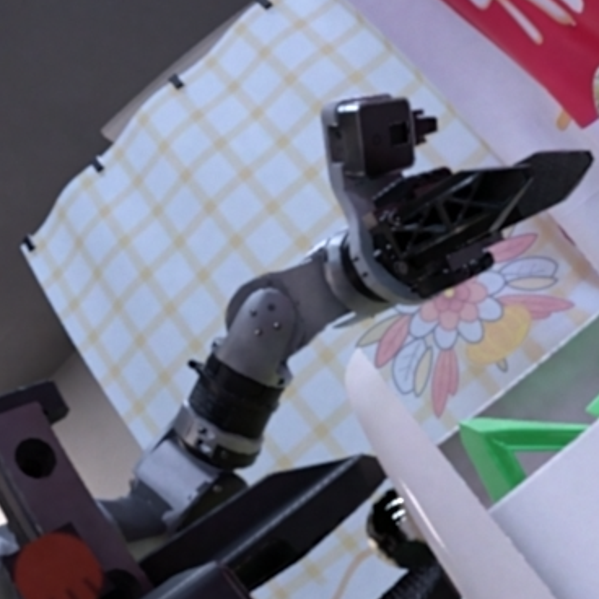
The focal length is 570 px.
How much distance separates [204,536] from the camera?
0.281ft

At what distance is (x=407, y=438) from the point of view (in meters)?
0.064

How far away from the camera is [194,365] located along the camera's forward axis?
0.386m

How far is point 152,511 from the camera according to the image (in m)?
0.350

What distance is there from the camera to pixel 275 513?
0.096 metres

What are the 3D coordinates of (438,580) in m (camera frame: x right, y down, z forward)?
(0.026, 0.054, 0.098)

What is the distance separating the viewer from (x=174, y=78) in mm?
791

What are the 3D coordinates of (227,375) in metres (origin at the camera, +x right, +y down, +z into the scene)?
(-0.047, 0.047, 0.361)

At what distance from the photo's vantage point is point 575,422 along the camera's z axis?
0.682 feet

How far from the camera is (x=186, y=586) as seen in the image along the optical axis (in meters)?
0.056

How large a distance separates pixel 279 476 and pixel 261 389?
263mm

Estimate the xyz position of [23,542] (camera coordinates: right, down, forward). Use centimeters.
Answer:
(-3.8, 3.1, 6.6)

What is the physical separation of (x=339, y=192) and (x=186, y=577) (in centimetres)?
26.4

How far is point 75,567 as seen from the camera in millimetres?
58
